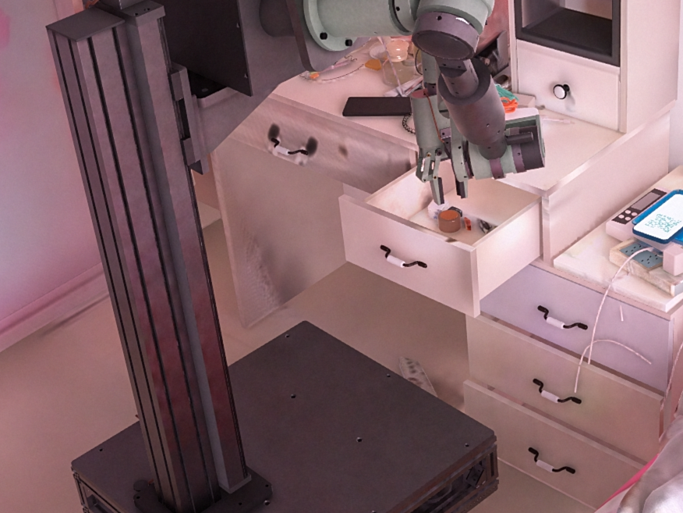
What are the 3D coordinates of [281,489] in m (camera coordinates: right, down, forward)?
(-0.106, 0.407, 2.407)

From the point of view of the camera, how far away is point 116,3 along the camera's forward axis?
189.6cm

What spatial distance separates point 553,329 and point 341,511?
1.850ft

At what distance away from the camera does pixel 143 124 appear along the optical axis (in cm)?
197.8

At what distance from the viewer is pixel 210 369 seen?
220.6 centimetres

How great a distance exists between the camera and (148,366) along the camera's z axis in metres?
2.16

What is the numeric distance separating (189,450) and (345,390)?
0.43 metres

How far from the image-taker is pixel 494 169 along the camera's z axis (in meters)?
2.08

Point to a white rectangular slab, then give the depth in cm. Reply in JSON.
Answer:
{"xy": [681, 208], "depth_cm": 252.6}

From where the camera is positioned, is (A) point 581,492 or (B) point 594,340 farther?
(A) point 581,492

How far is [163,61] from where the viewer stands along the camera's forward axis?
192.3 cm

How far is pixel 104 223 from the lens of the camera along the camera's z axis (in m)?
2.05

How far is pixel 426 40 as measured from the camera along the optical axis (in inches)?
68.87

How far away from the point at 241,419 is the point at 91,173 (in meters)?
0.74

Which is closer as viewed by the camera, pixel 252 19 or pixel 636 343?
pixel 252 19

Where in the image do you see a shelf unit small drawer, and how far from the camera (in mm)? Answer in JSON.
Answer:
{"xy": [579, 82], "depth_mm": 2593}

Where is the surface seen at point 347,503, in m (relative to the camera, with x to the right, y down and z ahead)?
(0.010, 0.423, 2.361)

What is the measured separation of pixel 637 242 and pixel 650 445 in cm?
37.6

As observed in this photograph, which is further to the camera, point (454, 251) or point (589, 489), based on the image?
point (589, 489)

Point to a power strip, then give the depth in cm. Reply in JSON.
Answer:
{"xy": [670, 270], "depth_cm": 239.5}
